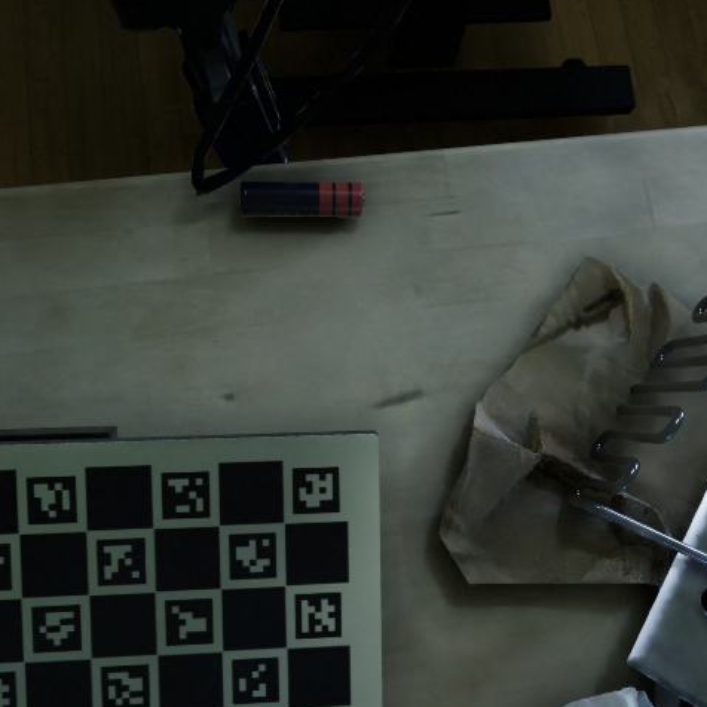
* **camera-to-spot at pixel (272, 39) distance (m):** 1.394
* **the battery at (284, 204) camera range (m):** 0.351
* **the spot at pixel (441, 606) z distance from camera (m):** 0.336
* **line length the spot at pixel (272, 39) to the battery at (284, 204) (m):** 1.137
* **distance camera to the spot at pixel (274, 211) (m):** 0.353
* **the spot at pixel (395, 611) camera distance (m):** 0.335
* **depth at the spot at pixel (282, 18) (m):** 1.235
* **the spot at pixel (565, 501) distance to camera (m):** 0.338
